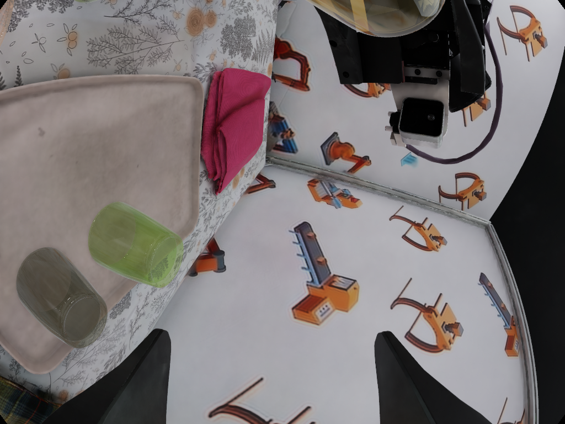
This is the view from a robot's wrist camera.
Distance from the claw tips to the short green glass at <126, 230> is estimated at 195 mm.
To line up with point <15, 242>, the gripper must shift left.
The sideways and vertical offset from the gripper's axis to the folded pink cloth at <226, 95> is 95 mm to the left and 204 mm up.
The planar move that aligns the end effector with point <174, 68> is 142 mm to the left and 219 mm up.
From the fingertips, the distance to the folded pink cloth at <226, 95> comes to 410 mm.
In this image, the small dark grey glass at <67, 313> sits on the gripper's left.
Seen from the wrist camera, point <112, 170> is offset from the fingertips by 187 mm to the left.
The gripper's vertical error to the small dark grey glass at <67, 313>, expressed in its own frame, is 14 mm down.
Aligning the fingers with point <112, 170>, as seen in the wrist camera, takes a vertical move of 83 mm up.
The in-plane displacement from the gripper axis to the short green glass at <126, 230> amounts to 153 mm to the left and 22 mm up.
